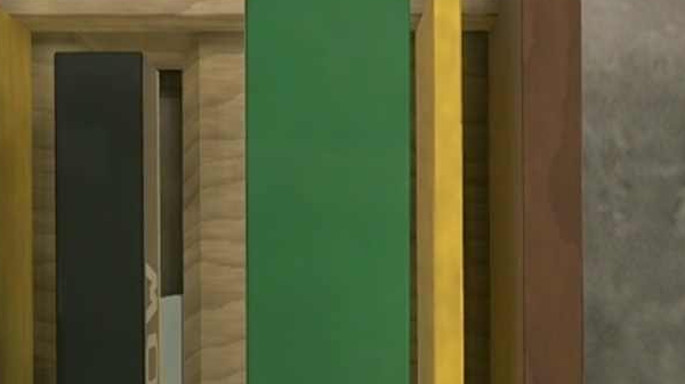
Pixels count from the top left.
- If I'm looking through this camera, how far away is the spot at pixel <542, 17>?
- 22.0 cm
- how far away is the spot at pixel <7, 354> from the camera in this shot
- 24.0 cm
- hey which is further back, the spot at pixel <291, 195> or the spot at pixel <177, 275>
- the spot at pixel <177, 275>
